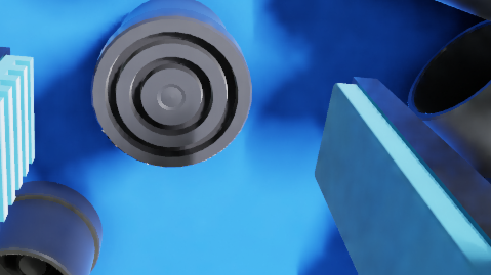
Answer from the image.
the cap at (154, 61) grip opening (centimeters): 3.3
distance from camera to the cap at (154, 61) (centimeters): 11.8
